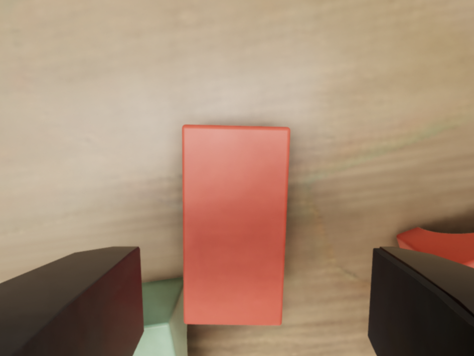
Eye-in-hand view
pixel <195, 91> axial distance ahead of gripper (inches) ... 2.0
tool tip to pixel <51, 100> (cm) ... 10.1
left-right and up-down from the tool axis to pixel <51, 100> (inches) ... 2.8 left, then 1.9 up
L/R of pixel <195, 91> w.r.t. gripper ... left
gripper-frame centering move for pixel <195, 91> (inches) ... 0.8 left, then 2.0 up
